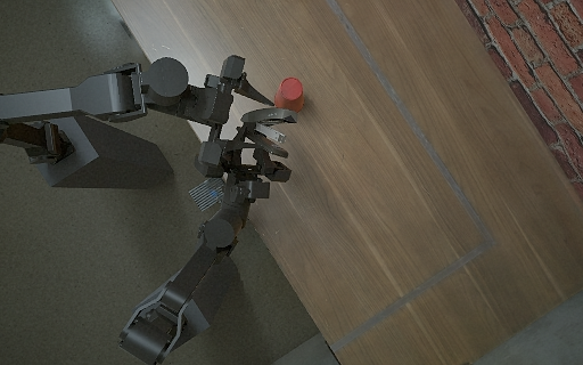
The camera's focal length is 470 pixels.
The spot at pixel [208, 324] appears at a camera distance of one hundred fifteen centimetres.
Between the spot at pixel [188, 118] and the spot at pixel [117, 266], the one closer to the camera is the spot at pixel [188, 118].
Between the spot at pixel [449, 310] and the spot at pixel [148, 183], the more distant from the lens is the spot at pixel [148, 183].
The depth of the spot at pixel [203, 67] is one hundred sixteen centimetres.
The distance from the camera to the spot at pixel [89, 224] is two hundred centimetres.
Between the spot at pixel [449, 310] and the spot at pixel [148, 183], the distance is one hundred twenty-six centimetres.
